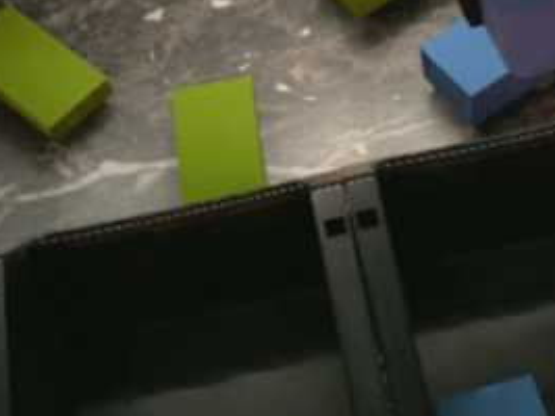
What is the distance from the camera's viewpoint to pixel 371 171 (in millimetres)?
460

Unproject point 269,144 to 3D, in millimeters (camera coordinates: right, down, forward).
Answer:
(-3, -25, 570)

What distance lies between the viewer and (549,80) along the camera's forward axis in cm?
56.5

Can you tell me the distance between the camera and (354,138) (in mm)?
565

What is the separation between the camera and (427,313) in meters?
0.515

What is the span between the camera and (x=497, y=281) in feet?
1.696

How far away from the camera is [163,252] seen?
0.509 metres

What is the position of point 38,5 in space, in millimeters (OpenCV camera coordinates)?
(-102, -87, 630)

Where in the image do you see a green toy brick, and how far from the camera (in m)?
[42,65], 0.590 m

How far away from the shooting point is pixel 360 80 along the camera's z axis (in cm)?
58.0

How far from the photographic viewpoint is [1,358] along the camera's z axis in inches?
17.43
